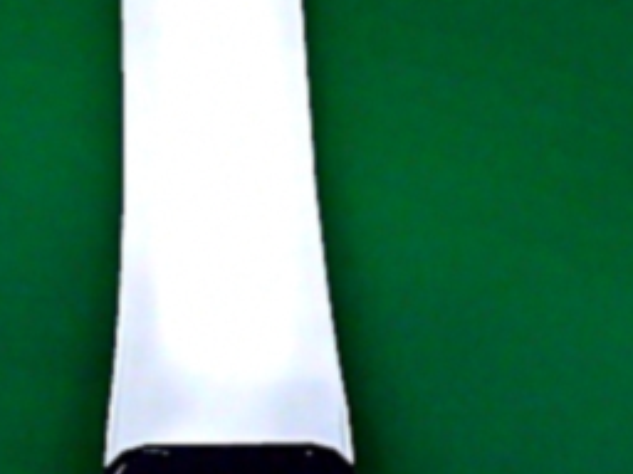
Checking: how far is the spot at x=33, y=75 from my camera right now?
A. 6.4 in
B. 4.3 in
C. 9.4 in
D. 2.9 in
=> A.
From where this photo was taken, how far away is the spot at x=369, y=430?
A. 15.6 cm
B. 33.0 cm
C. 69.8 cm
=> A.
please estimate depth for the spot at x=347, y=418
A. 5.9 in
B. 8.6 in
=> A.
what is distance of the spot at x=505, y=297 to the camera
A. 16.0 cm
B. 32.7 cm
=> A.
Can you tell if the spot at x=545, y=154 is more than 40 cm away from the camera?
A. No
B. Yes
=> A.
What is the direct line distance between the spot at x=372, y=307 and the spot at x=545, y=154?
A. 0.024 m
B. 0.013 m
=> A.
